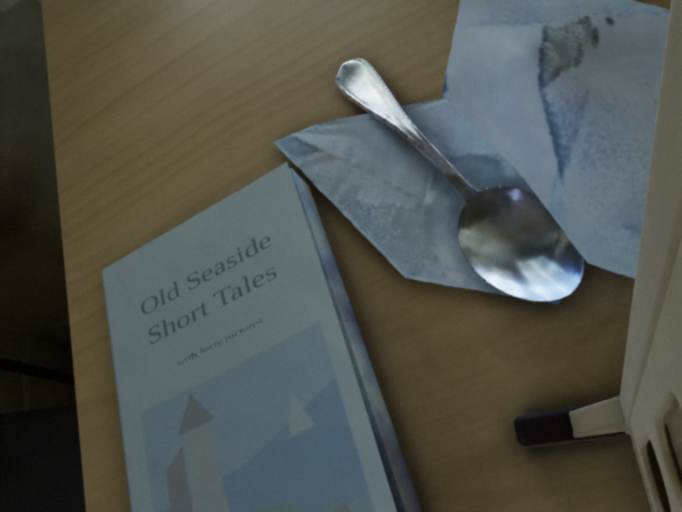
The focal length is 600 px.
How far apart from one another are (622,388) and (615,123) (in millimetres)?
110

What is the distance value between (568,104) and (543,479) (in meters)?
0.149

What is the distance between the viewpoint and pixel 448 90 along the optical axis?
248 millimetres

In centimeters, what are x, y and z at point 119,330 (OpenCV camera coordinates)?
(-12.0, 4.0, 32.3)

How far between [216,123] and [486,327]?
0.220m

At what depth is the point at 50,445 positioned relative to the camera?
66.8cm

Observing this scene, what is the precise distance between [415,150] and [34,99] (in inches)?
26.97

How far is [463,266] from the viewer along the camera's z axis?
0.919 feet

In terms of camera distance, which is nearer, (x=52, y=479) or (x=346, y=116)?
(x=346, y=116)

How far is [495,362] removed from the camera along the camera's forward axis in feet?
0.861

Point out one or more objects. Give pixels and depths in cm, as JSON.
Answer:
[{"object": "paperback", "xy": [279, 412], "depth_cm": 26.3}, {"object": "steel spoon", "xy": [507, 258], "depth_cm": 27.2}]

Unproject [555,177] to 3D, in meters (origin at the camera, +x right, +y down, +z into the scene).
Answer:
(0.089, -0.032, 0.247)

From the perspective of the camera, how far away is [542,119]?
239 millimetres

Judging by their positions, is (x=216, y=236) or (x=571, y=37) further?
(x=216, y=236)

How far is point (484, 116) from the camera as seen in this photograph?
0.248 m

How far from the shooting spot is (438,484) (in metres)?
0.253

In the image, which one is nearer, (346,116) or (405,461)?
(405,461)

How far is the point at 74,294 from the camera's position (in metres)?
0.379
